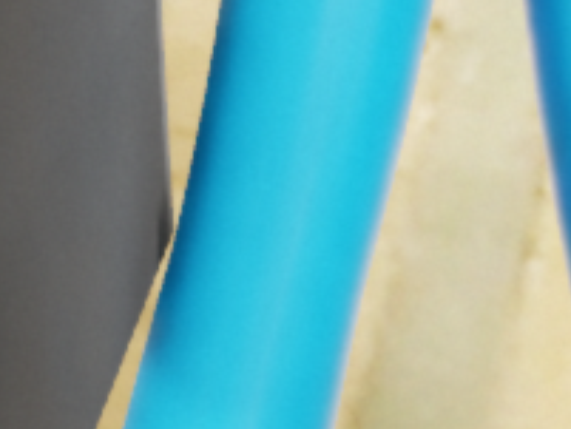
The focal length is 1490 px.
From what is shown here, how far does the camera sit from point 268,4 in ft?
0.290

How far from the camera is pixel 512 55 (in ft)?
0.584

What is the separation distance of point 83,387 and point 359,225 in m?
0.020

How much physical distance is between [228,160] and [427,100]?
0.302ft

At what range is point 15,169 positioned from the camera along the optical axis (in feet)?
0.212

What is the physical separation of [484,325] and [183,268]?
0.082m

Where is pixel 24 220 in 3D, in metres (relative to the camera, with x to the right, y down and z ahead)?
(-0.011, 0.000, 0.066)

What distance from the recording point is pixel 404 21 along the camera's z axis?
0.089 metres

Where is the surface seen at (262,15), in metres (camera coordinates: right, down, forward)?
(-0.001, -0.012, 0.089)

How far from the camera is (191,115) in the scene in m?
0.184

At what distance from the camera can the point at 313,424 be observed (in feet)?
0.296

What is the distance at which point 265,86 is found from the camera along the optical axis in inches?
3.48

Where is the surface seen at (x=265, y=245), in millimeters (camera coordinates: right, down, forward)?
(-1, 2, 88)

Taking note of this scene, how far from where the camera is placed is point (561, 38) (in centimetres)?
8.8

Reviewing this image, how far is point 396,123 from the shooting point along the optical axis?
91 mm

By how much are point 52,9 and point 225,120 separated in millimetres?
22
